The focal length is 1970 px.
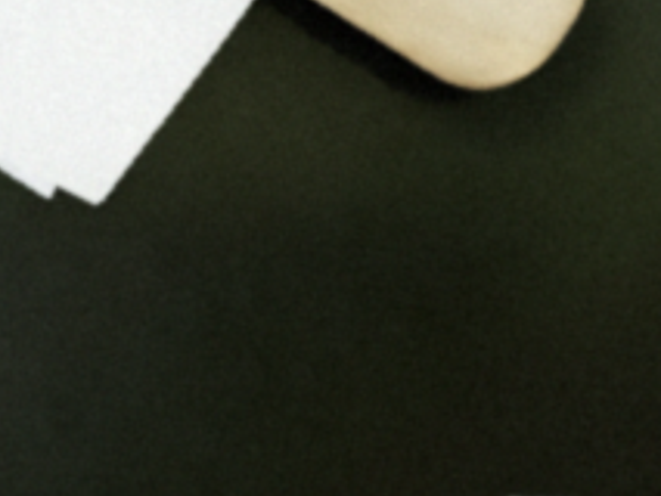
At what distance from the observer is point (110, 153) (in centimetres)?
21.1

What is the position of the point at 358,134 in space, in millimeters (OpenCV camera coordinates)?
(3, -12, 212)

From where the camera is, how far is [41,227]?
0.216 meters

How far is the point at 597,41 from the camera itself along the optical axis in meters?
0.208

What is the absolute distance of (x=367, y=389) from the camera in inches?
8.63

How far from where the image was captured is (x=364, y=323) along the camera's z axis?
8.55 inches

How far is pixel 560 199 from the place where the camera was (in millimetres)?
213

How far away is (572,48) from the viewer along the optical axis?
20.9 cm

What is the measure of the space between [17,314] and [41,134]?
0.83 inches

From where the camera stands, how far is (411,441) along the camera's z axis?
221 millimetres

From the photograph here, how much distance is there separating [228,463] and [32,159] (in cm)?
4.1

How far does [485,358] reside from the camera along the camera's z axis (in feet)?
0.714

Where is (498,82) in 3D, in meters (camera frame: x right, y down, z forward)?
(0.017, -0.017, 0.199)

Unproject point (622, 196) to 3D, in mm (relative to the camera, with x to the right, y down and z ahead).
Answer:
(31, -6, 212)
